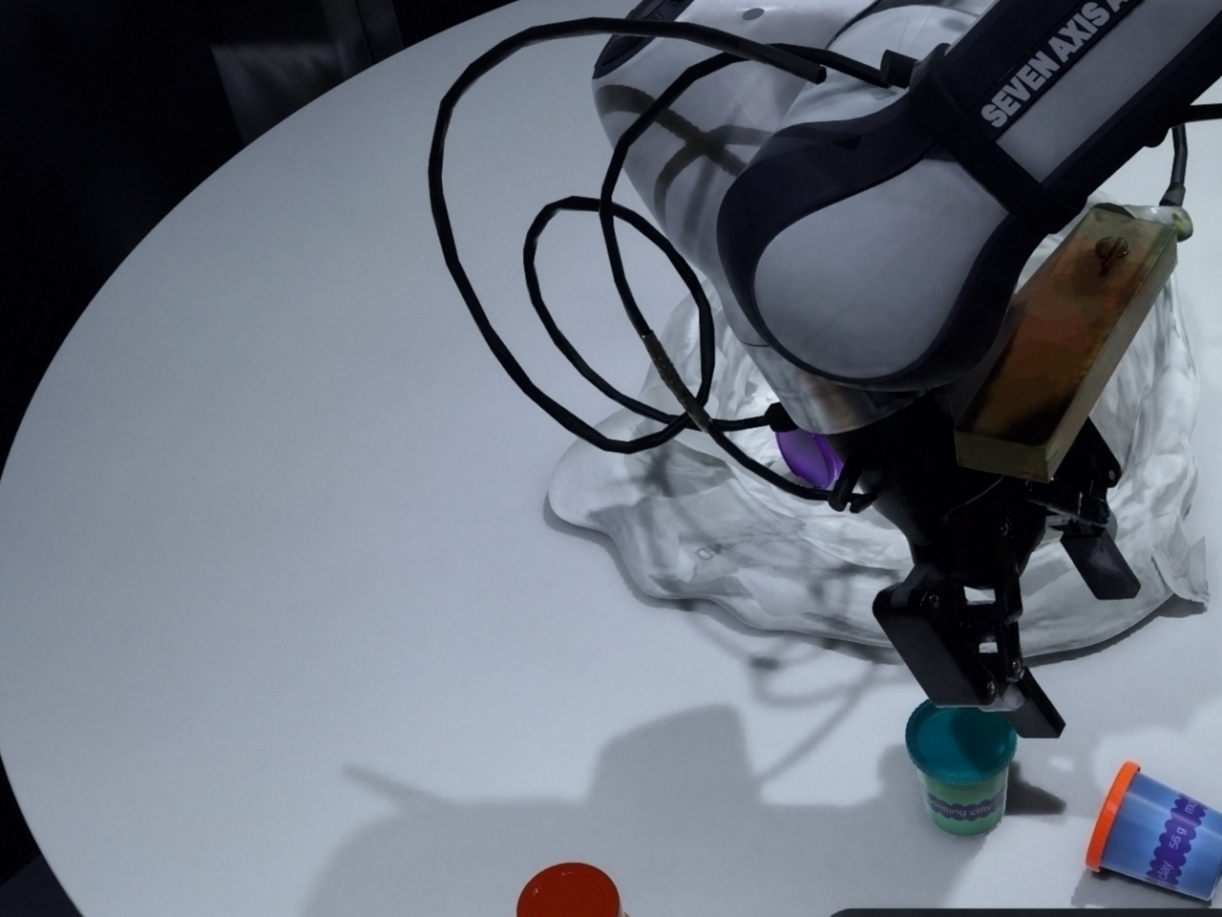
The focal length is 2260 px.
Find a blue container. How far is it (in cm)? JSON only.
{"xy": [1191, 840], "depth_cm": 99.5}
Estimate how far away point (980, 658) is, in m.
0.93
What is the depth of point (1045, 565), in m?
1.14
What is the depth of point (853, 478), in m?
0.89
